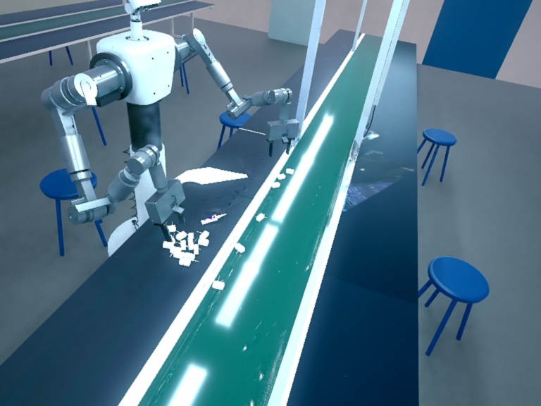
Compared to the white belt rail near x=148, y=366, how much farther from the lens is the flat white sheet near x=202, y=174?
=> 0.82m
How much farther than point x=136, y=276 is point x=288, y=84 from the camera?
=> 1.85m
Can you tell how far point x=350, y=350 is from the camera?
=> 1.16m
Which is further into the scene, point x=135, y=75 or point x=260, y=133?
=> point x=260, y=133
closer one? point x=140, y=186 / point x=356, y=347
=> point x=356, y=347
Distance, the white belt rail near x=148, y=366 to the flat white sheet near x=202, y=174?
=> 1.02m
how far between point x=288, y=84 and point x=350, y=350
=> 2.47m
